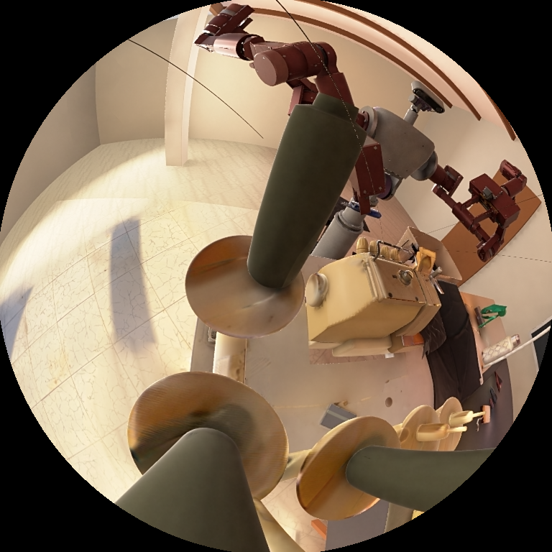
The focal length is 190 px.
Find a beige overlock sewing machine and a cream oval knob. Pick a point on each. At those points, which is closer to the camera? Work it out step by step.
Beige overlock sewing machine: pixel (377, 287), depth ≈ 27.2 cm
Cream oval knob: pixel (314, 299), depth ≈ 34.1 cm
Comparison: 27.2 < 34.1
Closer to the camera: beige overlock sewing machine
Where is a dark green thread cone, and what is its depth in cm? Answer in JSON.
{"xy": [291, 214], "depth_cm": 11.7}
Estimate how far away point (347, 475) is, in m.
0.10
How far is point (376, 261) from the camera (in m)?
0.30
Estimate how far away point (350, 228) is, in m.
0.83
